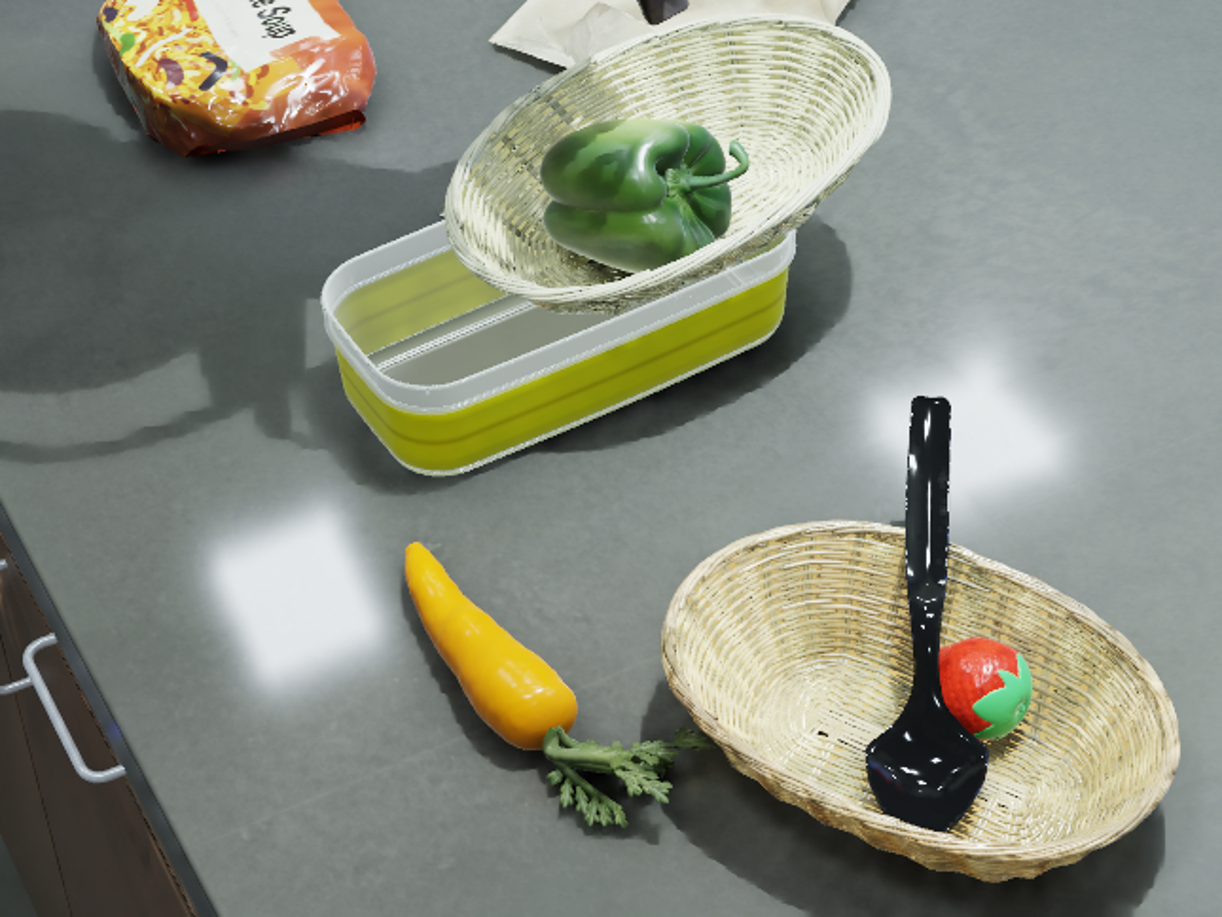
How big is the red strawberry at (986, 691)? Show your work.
True span ≈ 4.4 cm
Endpoints: (986, 638), (986, 740)
Span in the image = 740 − 638 = 102 px
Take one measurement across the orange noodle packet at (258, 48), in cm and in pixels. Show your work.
True span ≈ 13.9 cm
Endpoints: (117, 75), (356, 30)
Span in the image = √((356 − 117)² + (75 − 30)²) = 243 px
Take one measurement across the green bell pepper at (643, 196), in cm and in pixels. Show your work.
True span ≈ 8.9 cm
Endpoints: (549, 196), (731, 196)
Span in the image = 731 − 549 = 182 px
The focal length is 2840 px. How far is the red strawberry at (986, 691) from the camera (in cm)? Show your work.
Distance from the camera = focal length × true span / span in the image = 2840 × 4.4 / 102 = 122.5 cm
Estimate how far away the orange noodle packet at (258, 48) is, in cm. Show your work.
Distance from the camera = focal length × true span / span in the image = 2840 × 13.9 / 243 = 162.5 cm
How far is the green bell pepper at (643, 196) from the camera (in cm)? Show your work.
Distance from the camera = focal length × true span / span in the image = 2840 × 8.9 / 182 = 138.9 cm
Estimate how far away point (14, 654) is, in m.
1.74
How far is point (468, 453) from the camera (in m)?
1.38
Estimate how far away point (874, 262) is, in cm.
149.0
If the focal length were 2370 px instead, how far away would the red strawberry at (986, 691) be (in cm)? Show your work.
Distance from the camera = focal length × true span / span in the image = 2370 × 4.4 / 102 = 102.2 cm
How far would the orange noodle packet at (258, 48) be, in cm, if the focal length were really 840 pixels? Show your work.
Distance from the camera = focal length × true span / span in the image = 840 × 13.9 / 243 = 48.0 cm
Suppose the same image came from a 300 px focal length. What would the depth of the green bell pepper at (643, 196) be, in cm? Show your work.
Distance from the camera = focal length × true span / span in the image = 300 × 8.9 / 182 = 14.7 cm
